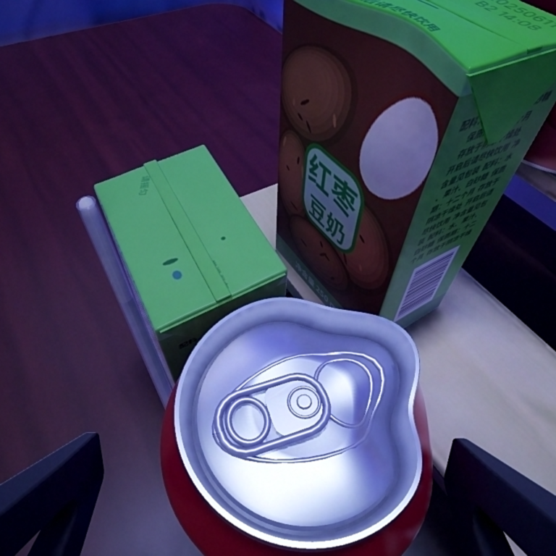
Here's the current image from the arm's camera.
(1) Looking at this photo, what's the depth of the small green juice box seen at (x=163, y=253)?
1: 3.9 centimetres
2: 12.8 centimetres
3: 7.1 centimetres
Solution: 2
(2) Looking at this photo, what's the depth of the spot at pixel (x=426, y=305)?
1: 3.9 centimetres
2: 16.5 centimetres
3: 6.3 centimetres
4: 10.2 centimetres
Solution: 2
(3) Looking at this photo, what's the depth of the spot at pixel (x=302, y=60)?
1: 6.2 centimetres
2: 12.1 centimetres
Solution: 2
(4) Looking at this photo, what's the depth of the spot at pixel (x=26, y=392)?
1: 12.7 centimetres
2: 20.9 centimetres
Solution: 2
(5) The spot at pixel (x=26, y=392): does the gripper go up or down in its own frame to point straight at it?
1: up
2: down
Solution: 2
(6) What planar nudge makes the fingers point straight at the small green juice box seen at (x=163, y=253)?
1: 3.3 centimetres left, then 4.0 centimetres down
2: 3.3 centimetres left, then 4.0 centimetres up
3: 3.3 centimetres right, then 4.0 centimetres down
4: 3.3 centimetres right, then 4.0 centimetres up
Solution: 2
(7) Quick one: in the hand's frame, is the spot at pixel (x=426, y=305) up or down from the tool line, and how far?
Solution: 0.9 centimetres up
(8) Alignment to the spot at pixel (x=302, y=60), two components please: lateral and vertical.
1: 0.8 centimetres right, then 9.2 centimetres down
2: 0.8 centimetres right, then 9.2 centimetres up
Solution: 2
